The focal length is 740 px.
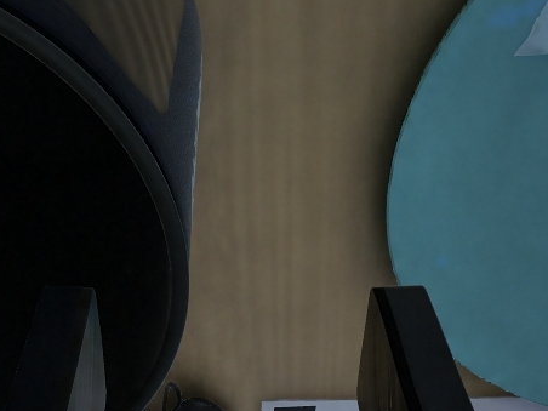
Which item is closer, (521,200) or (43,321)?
(43,321)

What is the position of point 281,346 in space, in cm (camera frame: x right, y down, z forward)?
(0.4, 6.8, 35.6)

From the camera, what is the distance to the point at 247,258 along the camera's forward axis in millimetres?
330

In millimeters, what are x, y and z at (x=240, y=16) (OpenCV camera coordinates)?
(-13, -70, 278)

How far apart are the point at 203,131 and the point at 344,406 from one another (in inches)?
6.51

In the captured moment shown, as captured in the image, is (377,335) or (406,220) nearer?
(377,335)

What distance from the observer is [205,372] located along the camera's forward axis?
0.36m

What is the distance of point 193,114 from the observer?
16.4 centimetres

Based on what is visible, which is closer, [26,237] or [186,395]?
[26,237]

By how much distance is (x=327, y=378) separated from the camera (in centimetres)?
36.8

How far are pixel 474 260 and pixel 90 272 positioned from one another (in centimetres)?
19.2

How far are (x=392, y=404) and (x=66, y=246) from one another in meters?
0.15

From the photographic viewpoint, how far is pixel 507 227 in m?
0.33

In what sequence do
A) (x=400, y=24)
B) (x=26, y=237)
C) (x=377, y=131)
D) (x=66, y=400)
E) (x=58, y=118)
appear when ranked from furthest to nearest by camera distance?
(x=377, y=131) → (x=400, y=24) → (x=58, y=118) → (x=26, y=237) → (x=66, y=400)

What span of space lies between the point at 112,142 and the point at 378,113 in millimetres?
108

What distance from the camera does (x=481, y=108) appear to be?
29.4 cm

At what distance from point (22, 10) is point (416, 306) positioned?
2.65 inches

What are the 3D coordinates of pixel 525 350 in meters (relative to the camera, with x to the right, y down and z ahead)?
(0.118, 0.069, 0.354)

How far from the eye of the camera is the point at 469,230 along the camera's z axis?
0.32 metres

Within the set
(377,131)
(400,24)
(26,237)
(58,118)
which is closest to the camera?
(26,237)

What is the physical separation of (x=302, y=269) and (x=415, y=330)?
24.5cm

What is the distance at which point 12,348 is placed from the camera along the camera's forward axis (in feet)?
0.57

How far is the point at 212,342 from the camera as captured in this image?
352 mm
